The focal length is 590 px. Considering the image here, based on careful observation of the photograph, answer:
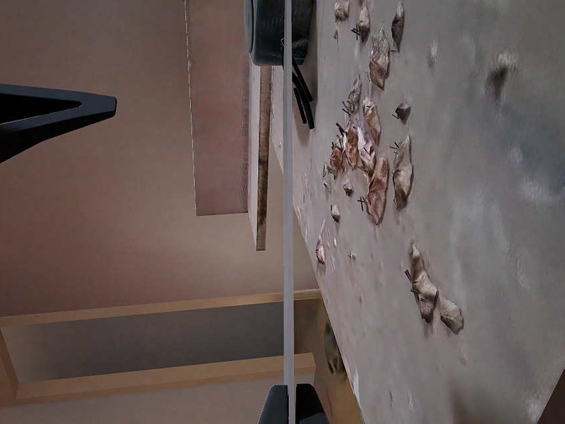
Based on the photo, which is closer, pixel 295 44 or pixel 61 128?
pixel 61 128

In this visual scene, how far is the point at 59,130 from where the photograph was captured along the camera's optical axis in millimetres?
253

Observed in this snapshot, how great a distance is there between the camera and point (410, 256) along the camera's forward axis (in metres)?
0.267

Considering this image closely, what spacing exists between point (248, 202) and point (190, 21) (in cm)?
25.9

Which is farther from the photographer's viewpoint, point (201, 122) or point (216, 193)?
point (216, 193)

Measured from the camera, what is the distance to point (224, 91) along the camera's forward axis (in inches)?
28.15

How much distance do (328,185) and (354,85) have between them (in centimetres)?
9.3

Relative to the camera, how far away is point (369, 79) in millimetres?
306

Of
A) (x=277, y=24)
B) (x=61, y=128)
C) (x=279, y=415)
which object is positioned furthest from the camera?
(x=277, y=24)

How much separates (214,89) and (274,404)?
63.3cm

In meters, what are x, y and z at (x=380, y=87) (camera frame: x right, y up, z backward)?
(0.048, 0.061, -0.292)

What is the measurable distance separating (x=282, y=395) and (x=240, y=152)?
667 mm

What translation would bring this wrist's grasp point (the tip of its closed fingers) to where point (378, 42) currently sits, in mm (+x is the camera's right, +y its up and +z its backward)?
(45, 121, -164)

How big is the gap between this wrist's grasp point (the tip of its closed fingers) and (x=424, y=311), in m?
0.144

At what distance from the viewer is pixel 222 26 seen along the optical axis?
2.192 feet

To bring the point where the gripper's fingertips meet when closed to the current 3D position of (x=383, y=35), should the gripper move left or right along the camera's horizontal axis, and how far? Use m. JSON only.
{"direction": "right", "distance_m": 0.046}

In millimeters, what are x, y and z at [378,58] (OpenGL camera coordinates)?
(46, 74, -286)

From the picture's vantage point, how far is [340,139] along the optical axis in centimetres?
36.0

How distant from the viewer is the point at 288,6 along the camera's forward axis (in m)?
0.124

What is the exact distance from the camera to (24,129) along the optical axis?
0.805ft

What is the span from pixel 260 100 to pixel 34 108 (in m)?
0.380

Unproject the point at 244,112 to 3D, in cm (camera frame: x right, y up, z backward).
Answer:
(-4.7, 12.3, -73.6)

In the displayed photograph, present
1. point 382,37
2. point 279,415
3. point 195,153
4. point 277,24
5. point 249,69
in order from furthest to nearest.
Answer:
point 195,153 > point 249,69 > point 277,24 > point 382,37 > point 279,415

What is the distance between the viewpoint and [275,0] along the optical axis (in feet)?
1.351

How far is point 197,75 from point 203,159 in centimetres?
11.6

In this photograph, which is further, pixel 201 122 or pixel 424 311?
pixel 201 122
